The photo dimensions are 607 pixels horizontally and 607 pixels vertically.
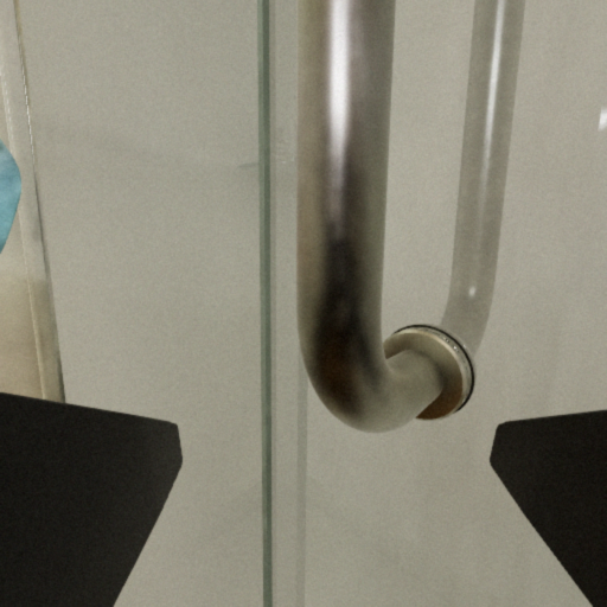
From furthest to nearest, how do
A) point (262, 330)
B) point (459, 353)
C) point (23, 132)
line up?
point (23, 132)
point (262, 330)
point (459, 353)

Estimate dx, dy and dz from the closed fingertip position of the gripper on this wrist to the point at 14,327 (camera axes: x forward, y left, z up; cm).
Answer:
(60.5, 60.4, -1.8)

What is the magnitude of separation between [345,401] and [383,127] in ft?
0.179

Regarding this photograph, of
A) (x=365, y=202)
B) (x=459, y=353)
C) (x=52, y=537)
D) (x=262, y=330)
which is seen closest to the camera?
(x=52, y=537)

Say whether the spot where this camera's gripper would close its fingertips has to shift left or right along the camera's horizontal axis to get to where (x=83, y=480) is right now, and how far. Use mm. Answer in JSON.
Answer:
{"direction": "left", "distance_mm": 38}

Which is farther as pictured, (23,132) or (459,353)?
(23,132)

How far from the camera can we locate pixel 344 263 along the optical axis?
0.203 feet

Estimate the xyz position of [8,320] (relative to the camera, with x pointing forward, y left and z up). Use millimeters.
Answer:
(676, 601, -35)

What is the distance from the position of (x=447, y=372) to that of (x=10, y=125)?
870mm

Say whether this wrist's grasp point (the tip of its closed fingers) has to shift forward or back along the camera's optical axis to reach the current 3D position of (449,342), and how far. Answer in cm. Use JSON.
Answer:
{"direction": "forward", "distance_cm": 2.9}

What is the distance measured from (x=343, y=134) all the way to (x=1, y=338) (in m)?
0.877

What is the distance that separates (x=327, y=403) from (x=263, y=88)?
0.458ft

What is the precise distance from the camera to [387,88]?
0.197ft

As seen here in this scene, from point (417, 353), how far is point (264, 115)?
0.399 ft

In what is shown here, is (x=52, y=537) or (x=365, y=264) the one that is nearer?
(x=52, y=537)

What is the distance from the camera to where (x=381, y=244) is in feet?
0.214

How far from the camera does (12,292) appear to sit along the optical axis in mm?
674

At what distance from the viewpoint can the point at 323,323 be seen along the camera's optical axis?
65 millimetres

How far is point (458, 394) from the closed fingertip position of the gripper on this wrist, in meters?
0.048

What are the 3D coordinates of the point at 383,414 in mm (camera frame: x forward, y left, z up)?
(77, -19, -26)

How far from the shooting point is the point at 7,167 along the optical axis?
0.284 meters

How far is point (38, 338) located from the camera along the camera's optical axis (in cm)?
69.5

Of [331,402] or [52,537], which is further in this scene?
[331,402]

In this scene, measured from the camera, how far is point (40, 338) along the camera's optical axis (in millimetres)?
697

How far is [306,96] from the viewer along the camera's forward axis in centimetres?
6.0

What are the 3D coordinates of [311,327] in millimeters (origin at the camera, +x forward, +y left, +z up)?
(67, -2, -5)
